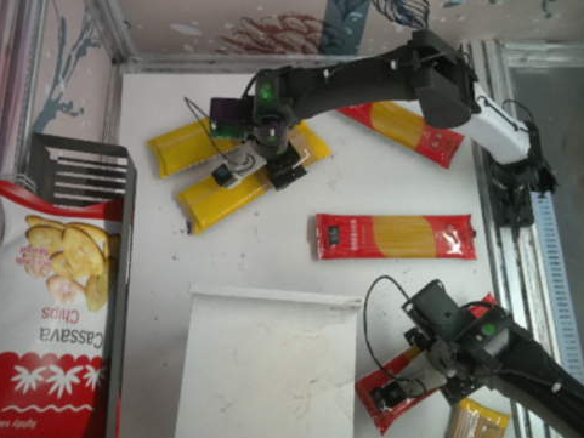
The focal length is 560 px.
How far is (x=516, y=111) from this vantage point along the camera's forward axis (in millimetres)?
1157

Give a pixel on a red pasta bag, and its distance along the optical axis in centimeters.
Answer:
[352,242], 101.5 centimeters

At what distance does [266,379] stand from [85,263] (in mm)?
239

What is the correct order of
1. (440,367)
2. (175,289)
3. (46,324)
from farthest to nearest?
(175,289) → (440,367) → (46,324)

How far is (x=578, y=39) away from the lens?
3.978 feet

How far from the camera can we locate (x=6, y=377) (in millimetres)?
520

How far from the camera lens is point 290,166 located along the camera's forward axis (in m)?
0.98

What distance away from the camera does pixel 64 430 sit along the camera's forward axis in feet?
1.85

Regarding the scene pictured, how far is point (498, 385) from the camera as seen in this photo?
65.3 cm

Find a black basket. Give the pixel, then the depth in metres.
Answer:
(41, 183), 0.653 metres

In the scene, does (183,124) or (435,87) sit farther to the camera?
(183,124)

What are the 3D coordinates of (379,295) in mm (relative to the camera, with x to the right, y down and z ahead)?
(158, 138, 1013)

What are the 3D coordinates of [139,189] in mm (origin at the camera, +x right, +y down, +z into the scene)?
(-290, -55, 1048)

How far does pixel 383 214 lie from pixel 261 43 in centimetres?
44.7

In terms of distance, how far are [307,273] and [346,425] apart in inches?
16.42

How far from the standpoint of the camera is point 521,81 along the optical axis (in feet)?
3.87

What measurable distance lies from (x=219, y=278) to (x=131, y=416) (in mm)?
272

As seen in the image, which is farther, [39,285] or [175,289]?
[175,289]

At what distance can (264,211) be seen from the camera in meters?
1.05
